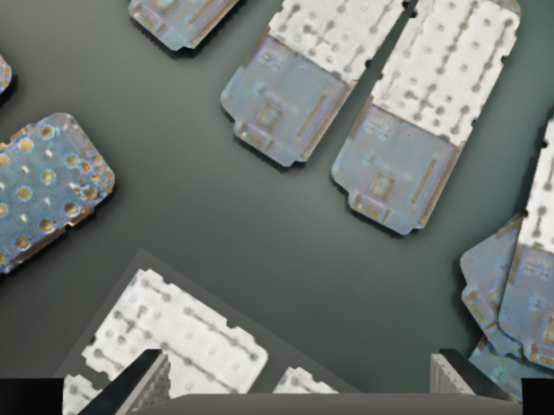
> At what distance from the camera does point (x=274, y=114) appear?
19.0 cm
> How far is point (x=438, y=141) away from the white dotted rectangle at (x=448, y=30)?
5.3 cm
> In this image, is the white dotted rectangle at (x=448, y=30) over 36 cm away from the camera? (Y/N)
N
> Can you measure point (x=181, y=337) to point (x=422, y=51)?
17.0 cm
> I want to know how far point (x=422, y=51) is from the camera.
19.1 cm
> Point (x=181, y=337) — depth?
18.6 cm
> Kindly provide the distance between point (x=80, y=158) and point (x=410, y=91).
15.2 cm
